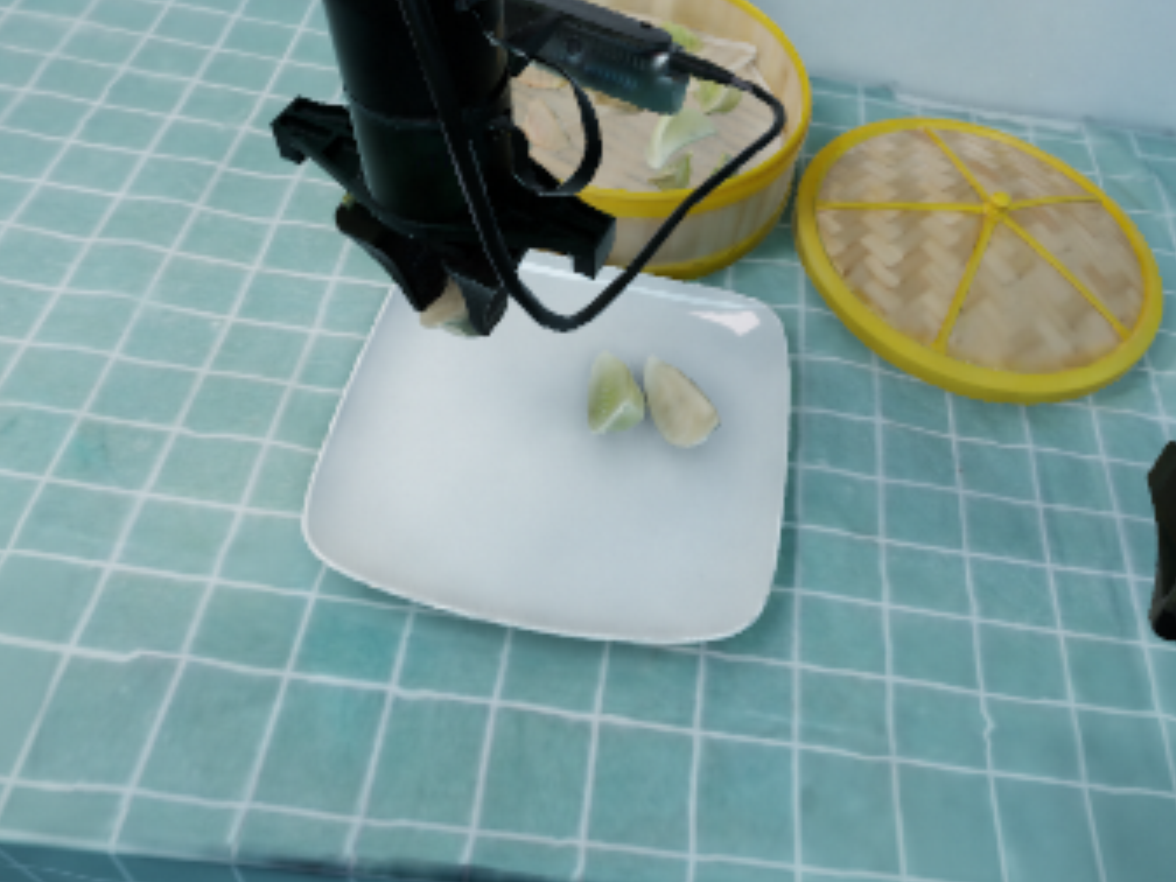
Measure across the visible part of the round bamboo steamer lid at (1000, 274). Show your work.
Real size: about 25.3 cm
Endpoints: (802, 175), (1147, 348)
Size in the image = sqrt((1147 - 802)^2 + (348 - 175)^2) = 386 px
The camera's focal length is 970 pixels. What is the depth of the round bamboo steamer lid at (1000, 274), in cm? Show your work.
Distance from the camera = focal length * real size / size in the image = 970 * 25.3 / 386 = 63.6 cm
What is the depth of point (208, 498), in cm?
48.2
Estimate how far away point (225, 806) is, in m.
0.402
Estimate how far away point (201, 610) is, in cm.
44.9
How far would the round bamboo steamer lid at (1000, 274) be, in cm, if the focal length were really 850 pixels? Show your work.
Distance from the camera = focal length * real size / size in the image = 850 * 25.3 / 386 = 55.7 cm
